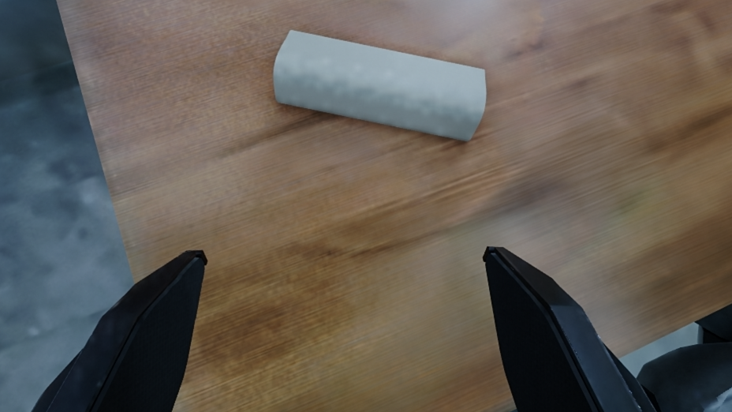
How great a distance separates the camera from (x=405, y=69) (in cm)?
27.1

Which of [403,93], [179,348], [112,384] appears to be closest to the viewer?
[112,384]

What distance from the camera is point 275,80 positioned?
265 mm

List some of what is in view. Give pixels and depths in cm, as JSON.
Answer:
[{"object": "pale grey oblong block", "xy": [335, 91], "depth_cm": 26.5}]

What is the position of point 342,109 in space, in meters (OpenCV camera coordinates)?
(-0.019, -0.080, 0.278)

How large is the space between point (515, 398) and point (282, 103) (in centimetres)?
26.6

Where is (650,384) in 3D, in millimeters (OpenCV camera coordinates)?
(270, 168, 326)

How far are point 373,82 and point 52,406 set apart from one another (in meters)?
0.251

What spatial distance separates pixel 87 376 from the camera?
0.194ft

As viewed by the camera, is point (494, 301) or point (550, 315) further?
point (494, 301)

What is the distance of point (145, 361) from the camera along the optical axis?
6.9cm

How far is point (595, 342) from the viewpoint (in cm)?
6.6

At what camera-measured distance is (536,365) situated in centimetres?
7.4

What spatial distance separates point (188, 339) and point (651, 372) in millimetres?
430

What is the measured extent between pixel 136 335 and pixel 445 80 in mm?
263

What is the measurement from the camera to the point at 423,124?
27.8cm

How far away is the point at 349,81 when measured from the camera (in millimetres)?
262

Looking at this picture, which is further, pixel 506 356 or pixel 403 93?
pixel 403 93
